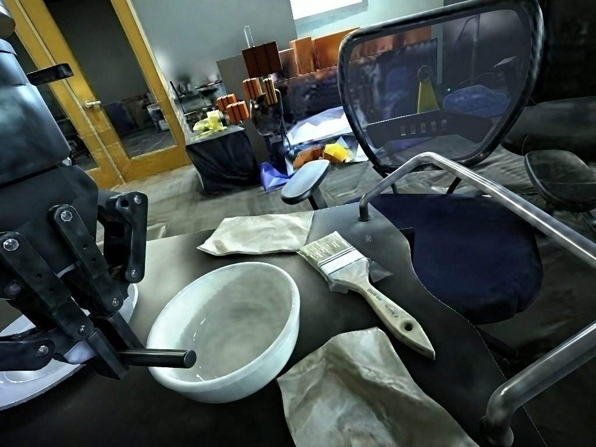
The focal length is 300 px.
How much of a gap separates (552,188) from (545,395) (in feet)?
2.060

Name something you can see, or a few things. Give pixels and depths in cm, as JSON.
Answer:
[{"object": "beige crumpled paper", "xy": [254, 240], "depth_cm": 45.3}, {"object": "paint brush", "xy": [329, 249], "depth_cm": 37.3}, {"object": "black marker", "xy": [176, 358], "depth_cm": 15.7}, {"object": "white bowl", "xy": [251, 325], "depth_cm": 30.4}]

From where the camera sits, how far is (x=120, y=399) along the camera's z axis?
27.6 cm

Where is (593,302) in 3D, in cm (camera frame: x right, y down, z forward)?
(99.7, 26.6, 99.7)

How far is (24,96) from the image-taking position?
0.124 m

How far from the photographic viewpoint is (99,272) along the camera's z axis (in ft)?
0.537

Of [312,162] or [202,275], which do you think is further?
[312,162]

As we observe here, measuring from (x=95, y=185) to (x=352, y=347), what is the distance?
214 mm

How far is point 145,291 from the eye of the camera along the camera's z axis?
41.0 cm

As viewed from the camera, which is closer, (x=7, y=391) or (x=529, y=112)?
(x=7, y=391)

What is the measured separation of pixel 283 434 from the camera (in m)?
0.219

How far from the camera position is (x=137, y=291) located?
15.46 inches

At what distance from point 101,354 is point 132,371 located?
16.1cm

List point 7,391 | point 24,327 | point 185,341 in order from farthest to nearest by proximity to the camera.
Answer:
1. point 24,327
2. point 7,391
3. point 185,341

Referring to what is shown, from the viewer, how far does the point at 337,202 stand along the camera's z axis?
6.532ft

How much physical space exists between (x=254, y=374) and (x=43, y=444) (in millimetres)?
216

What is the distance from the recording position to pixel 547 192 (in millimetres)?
539

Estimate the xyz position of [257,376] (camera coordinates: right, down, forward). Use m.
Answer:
(-0.028, 0.107, 0.207)
